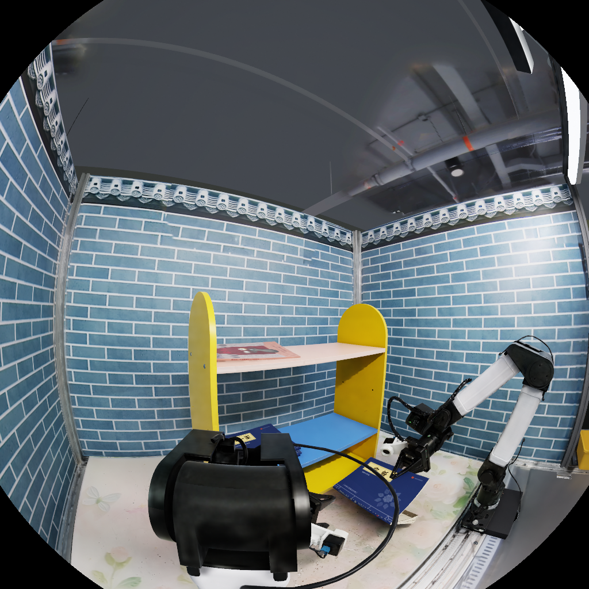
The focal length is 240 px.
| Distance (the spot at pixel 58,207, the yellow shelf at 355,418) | 1123 mm. |
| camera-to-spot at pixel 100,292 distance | 574 mm. |
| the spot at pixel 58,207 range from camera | 408 mm. |
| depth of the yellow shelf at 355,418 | 720 mm. |
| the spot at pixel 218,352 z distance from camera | 477 mm. |
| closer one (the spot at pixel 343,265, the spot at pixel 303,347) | The spot at pixel 303,347. |
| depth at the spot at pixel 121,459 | 508 mm. |
